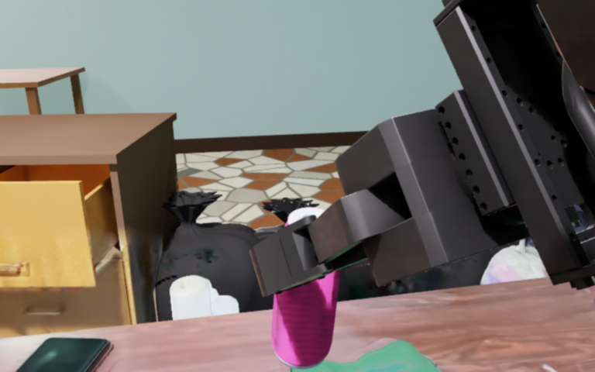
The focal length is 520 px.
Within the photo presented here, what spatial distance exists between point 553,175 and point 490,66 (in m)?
0.043

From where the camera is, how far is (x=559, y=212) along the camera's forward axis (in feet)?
0.506

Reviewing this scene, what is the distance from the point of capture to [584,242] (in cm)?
16.3

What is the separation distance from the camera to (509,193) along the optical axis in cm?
16.6

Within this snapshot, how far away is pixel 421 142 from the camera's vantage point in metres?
0.182

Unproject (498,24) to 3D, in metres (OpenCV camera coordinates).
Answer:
(0.072, -0.058, 0.186)

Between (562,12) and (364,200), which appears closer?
(562,12)

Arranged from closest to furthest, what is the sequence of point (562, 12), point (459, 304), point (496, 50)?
1. point (562, 12)
2. point (496, 50)
3. point (459, 304)

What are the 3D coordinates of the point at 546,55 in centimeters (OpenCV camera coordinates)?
(8.9, -4.6, 18.5)

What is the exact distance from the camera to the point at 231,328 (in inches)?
25.15

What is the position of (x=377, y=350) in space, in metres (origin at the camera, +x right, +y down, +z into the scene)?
(0.087, 0.179, 0.566)

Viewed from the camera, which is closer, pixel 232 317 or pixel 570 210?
pixel 570 210

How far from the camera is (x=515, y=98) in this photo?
0.590 ft

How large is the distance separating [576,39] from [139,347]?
0.612 metres

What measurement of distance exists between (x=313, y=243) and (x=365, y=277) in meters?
1.456

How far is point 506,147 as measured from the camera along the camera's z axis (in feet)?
0.537

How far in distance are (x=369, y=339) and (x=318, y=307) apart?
1.051ft

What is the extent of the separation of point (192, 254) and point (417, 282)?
2.286 feet

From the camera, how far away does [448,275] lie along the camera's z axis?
1614mm

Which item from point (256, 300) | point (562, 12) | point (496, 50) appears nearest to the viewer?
point (562, 12)

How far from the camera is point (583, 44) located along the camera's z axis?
0.244ft

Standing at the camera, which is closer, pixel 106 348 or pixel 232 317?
pixel 106 348

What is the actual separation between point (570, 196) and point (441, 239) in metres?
0.046
